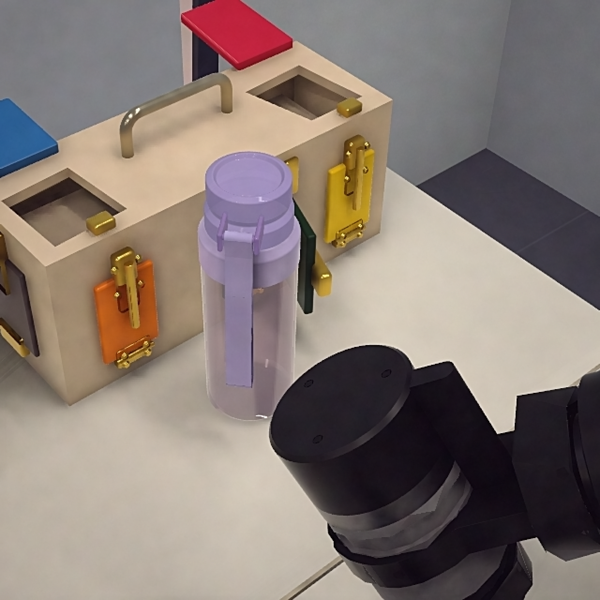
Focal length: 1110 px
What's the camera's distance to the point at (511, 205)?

2114 mm

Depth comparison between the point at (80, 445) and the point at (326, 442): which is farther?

the point at (80, 445)

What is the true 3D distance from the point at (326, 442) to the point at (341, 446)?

9 mm

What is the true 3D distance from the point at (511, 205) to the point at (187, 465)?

1500 mm

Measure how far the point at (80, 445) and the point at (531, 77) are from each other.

1550 mm

